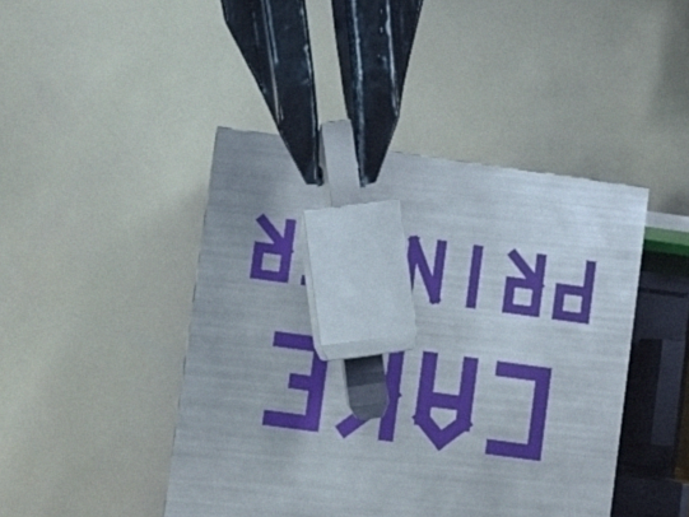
What's the camera depth reading for the light grey block at (355,331)?
Answer:
233 mm
Roughly how much farther back than the spot at pixel (255,348) is the spot at pixel (676,75)?
Answer:
96 mm
What's the distance from my viewpoint to the spot at pixel (63,338)?
Answer:
374 mm
Give me the depth of the spot at pixel (550,38).
Answer:
391 mm
What's the z-distance of the spot at pixel (41,499) from the camera?
Answer:
370 mm
